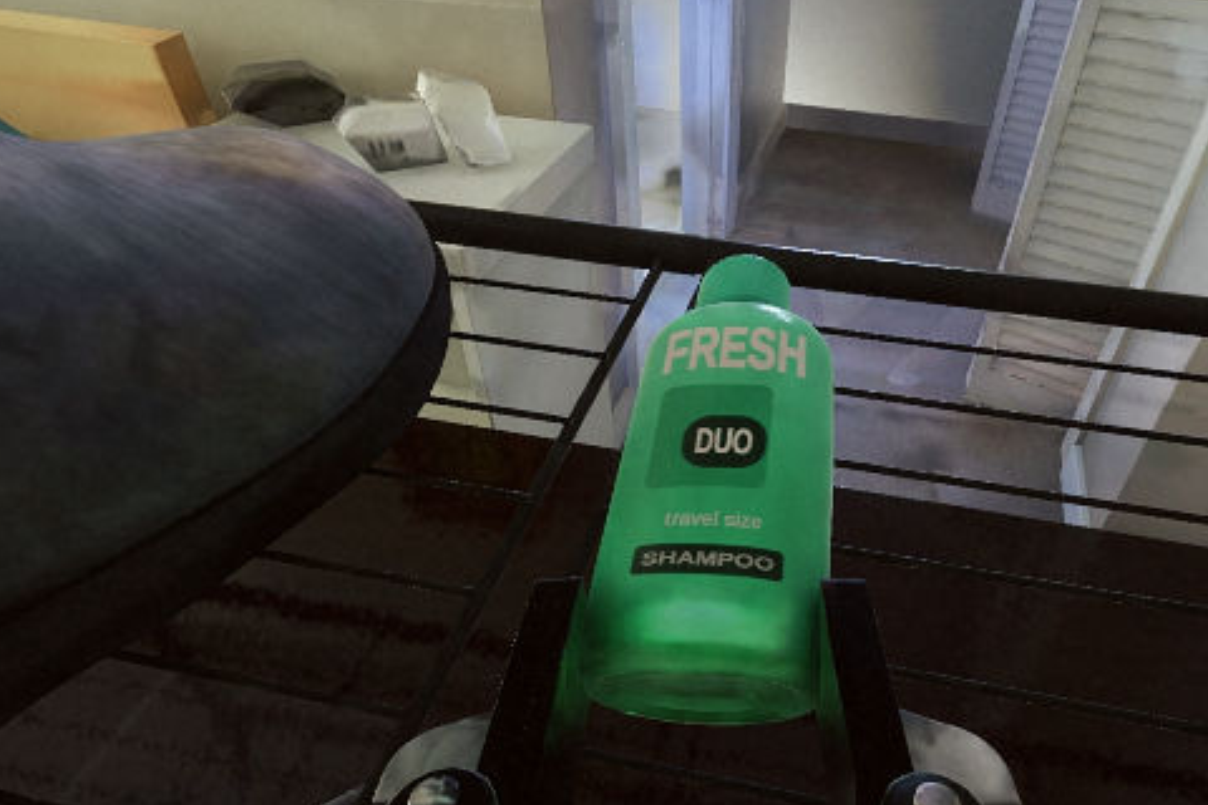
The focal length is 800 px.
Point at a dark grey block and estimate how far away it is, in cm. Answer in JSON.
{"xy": [285, 91], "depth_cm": 98.3}
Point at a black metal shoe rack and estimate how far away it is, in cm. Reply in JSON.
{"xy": [605, 242], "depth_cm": 28.4}
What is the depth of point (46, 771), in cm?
28.9
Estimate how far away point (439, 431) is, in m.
0.429
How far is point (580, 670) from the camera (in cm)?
11.9
